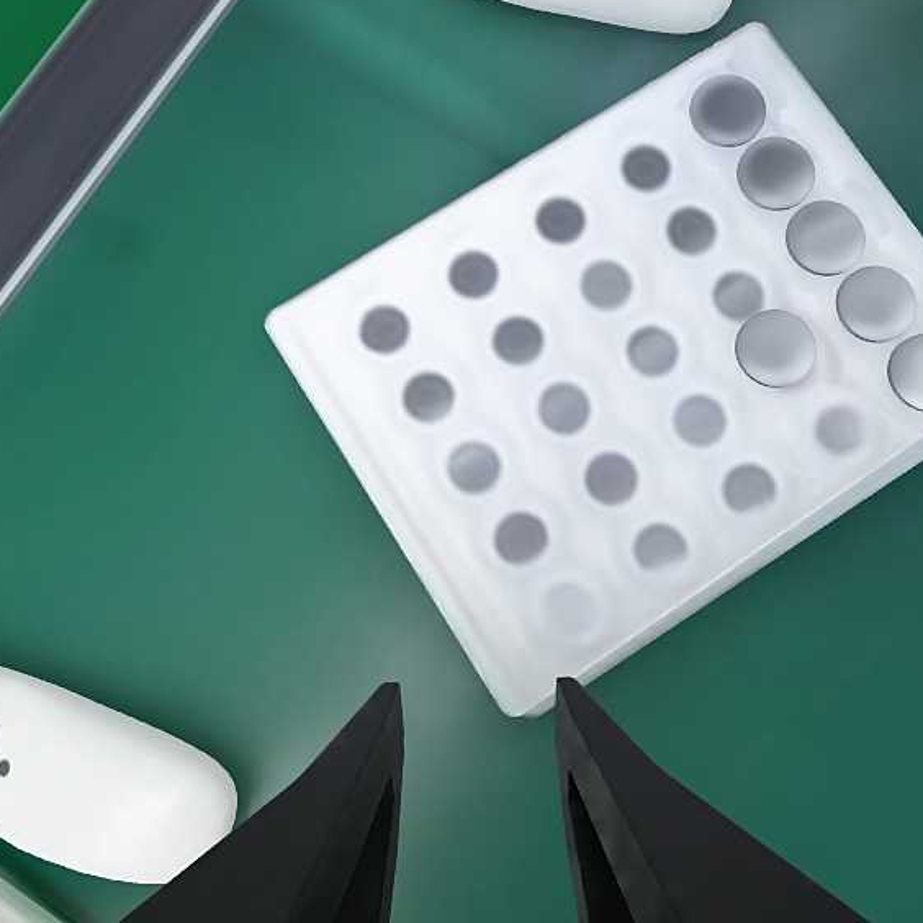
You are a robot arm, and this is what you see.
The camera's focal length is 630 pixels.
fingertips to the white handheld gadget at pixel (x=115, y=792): 11 cm
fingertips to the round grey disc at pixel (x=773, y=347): 11 cm
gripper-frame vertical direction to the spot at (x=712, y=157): up
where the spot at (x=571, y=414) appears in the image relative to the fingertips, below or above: above
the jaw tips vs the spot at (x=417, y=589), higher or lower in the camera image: lower
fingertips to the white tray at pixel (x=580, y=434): 7 cm
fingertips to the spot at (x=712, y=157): 15 cm
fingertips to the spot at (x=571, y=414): 8 cm
